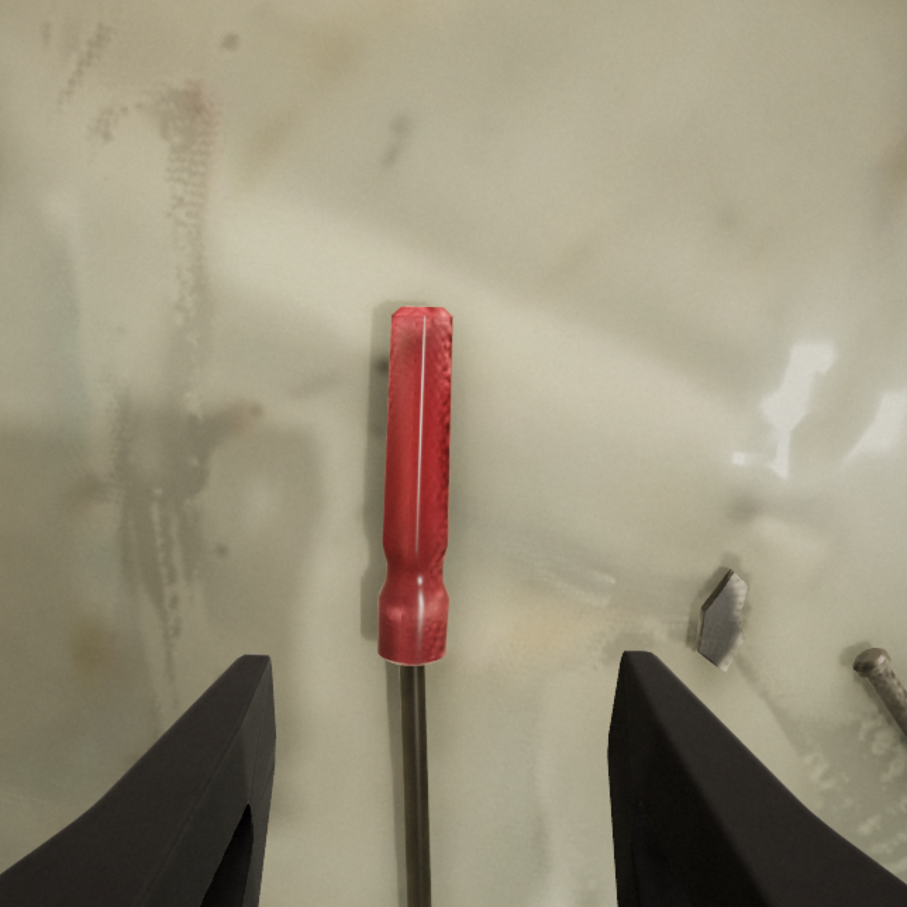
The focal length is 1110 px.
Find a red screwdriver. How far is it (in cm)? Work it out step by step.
Position in the image: (420, 351)
Edges: (379, 654), (444, 655)
Size in pixels = √((444 - 379)² + (655 - 654)²) = 65 px
True size ≈ 1.2 cm
Depth = focal length · true size / size in pixels = 1110 · 1.2 / 65 = 20.5 cm
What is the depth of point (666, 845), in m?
0.089
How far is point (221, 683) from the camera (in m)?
0.103
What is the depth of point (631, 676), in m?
0.104
